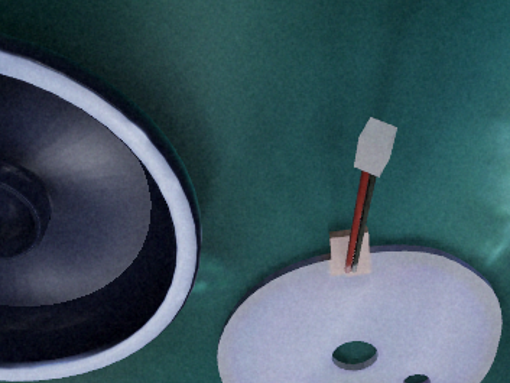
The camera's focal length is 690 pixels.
**Question:** Is point column 51, row 288 located on the left relative to the gripper in this image? Answer yes or no.
**Answer:** yes

**Question:** does the wired disc at pixel column 263, row 349 fall within 2 cm of gripper tips
Answer yes or no.
**Answer:** no

**Question:** How deep is point column 51, row 288 relative to the fingertips, in the gripper's pointing direction, in cm?
**Answer:** 1.8

**Question:** How far the fingers are from point column 153, row 156, in cm?
**Answer:** 2.3

